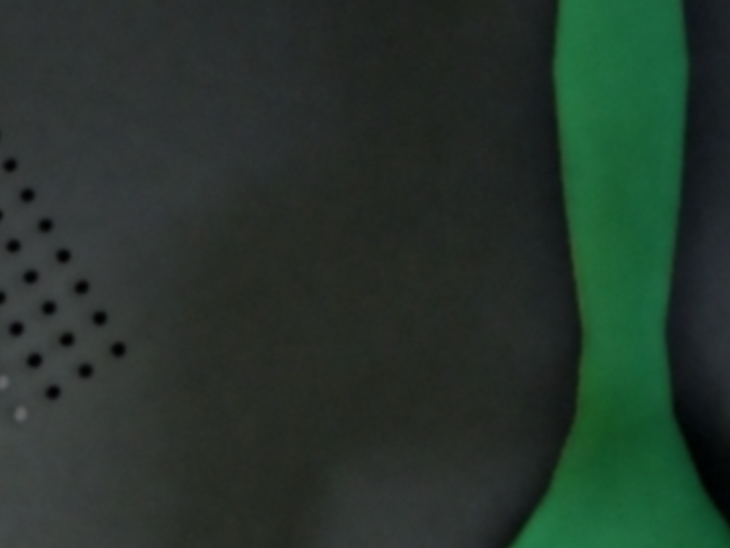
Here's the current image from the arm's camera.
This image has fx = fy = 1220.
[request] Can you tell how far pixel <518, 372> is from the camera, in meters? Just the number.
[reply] 0.221
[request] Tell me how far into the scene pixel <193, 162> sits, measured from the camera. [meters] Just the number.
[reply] 0.241
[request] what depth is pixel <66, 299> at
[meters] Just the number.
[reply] 0.239
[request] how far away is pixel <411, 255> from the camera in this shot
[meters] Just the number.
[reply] 0.229
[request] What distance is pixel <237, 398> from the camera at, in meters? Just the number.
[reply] 0.229
